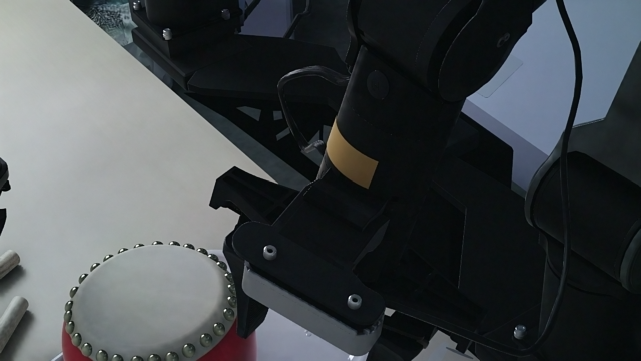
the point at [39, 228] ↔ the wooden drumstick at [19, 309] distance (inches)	4.5
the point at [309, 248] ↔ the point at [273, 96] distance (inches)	24.0
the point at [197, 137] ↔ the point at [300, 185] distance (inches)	44.0
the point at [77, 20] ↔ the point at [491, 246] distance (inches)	23.5
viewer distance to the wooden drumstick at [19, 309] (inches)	37.2
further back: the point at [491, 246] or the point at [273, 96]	point at [273, 96]
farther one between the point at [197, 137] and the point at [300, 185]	point at [300, 185]
